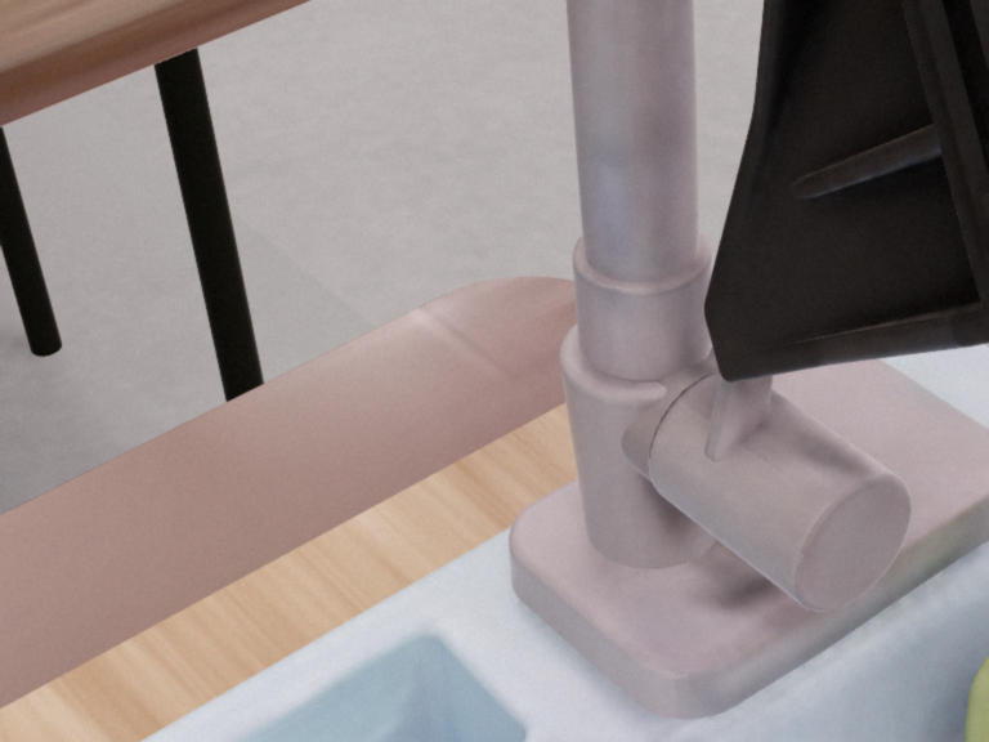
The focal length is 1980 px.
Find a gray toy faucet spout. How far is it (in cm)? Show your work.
Location: (647, 102)
Endpoints: (579, 192), (697, 188)
Size in the image = sqrt((697 - 579)^2 + (192 - 188)^2) = 118 px
Actual size ≈ 1.8 cm
Distance from the camera = focal length * actual size / size in the image = 1980 * 1.8 / 118 = 30.2 cm
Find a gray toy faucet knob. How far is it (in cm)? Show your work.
Location: (817, 510)
Endpoints: (675, 401), (886, 570)
Size in the image = sqrt((886 - 675)^2 + (570 - 401)^2) = 270 px
Actual size ≈ 4.2 cm
Distance from the camera = focal length * actual size / size in the image = 1980 * 4.2 / 270 = 30.8 cm
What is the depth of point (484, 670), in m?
0.340
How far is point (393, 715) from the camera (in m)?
0.354
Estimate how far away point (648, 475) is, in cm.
32.0
